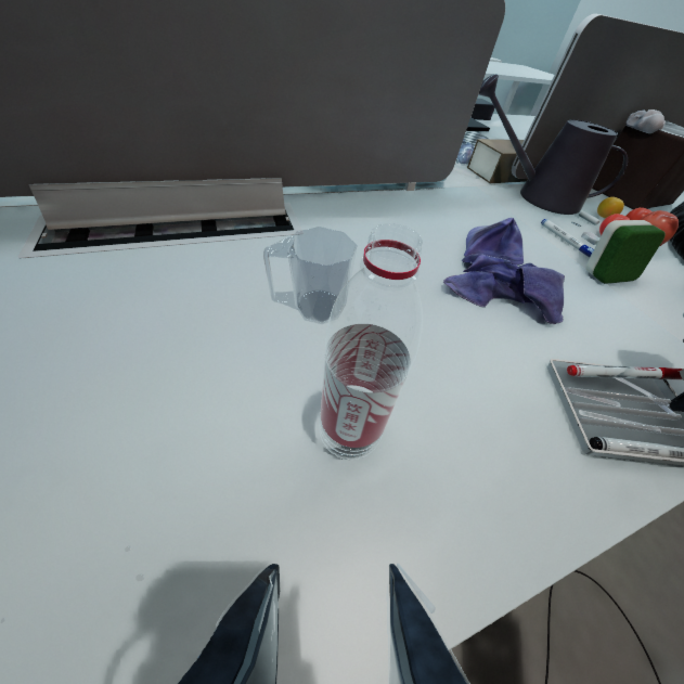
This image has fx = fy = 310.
Could you estimate how far the point at (x=323, y=492) is from the camera?
roughly 29.1 cm

Determine whether the red marker @ (x=658, y=375) is positioned farther from the camera than the hatch cover @ (x=103, y=202). Yes or no?
no

Would the purple cloth @ (x=482, y=282) be more than 90 cm from the camera in this shot? Yes or no?
no

which one is more distant the point at (x=293, y=349) or the water bottle @ (x=356, y=372)
the point at (x=293, y=349)

distance from camera to the clear grey mug @ (x=313, y=270)?
roughly 34.3 cm

Need to know if the point at (x=408, y=529) is further from the camera than the marker tray @ (x=608, y=416). Yes or no?
no

The hatch cover @ (x=103, y=202) is how far from the red marker @ (x=658, y=375)?
roughly 83.7 cm

The dark watering can @ (x=554, y=188) from the water bottle @ (x=356, y=372), distance?
roughly 79.8 cm

